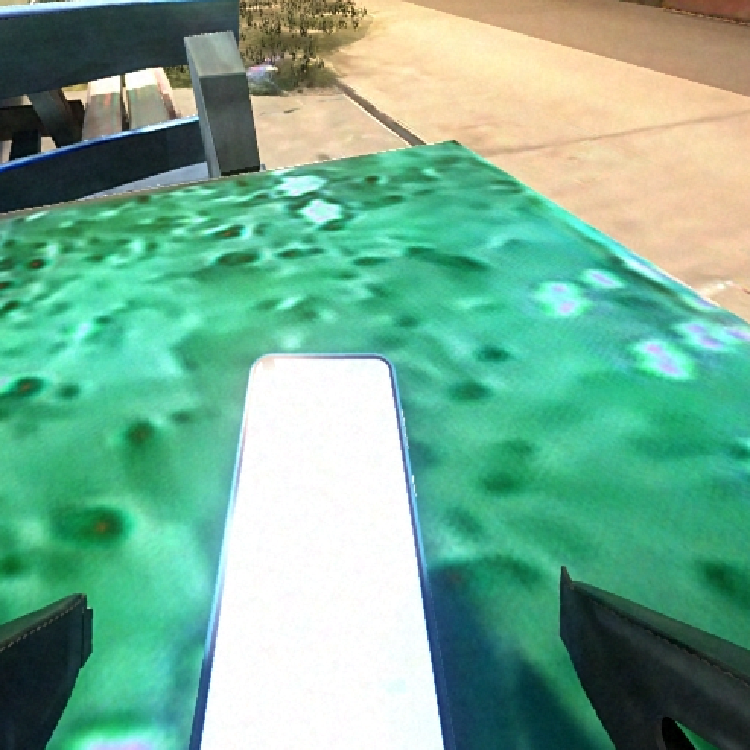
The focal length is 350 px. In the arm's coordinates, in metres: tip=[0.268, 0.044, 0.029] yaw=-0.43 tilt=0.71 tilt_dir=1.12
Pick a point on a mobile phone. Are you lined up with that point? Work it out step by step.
Mobile phone: at (341, 667)
Spot straight below the gripper: (326, 620)
Offset right in the image ≈ 0.005 m
Offset up in the image ≈ -0.012 m
Image right, in the arm's axes = (cos(yaw), sin(yaw)) = (cos(-0.43), sin(-0.43)) = (0.909, -0.417)
Image up, in the arm's axes = (-sin(yaw), cos(yaw)) = (0.417, 0.909)
Move = offset right * image right + offset up * image up = 0.005 * (0.909, -0.417) + (-0.012) * (0.417, 0.909) = (0.000, -0.013) m
Target = tip + move = (0.268, 0.044) + (0.000, -0.013) = (0.268, 0.031) m
Distance to move = sqrt(0.000^2 + (-0.013)^2) = 0.013 m
Lined up (within 0.02 m)? 0.013 < 0.02, so yes
